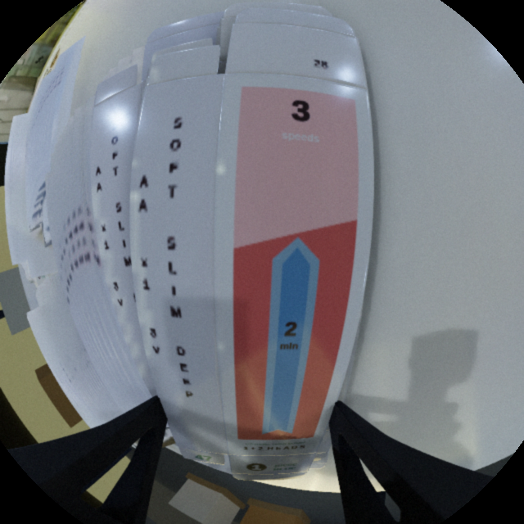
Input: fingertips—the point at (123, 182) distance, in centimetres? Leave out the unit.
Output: 10.7
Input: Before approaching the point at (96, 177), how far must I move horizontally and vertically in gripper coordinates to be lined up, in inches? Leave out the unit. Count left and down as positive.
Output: (2.5, -4.0)
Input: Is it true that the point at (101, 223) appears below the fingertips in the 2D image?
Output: no
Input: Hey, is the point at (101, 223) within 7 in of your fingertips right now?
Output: yes
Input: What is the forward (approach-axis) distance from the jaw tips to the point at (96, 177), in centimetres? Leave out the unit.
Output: 1.2
